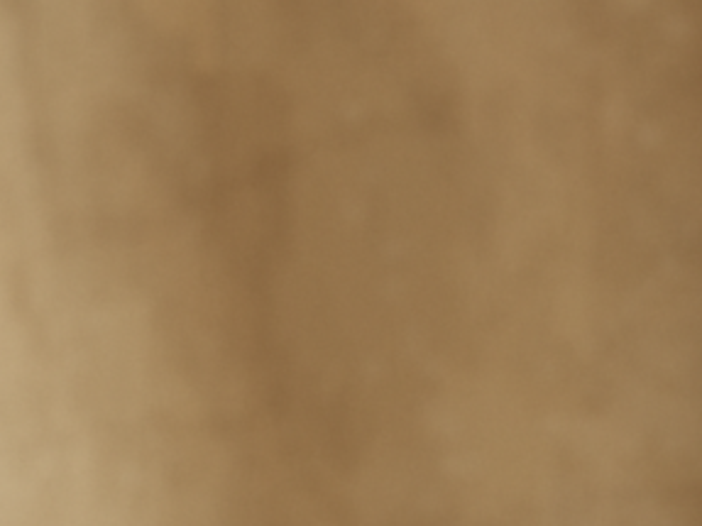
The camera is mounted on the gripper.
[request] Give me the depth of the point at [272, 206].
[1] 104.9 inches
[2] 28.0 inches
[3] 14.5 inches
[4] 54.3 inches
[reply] [3]
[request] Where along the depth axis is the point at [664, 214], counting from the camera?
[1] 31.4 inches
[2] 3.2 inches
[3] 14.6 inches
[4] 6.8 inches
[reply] [3]
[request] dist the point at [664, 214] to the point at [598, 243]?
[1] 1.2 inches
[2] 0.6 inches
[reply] [2]
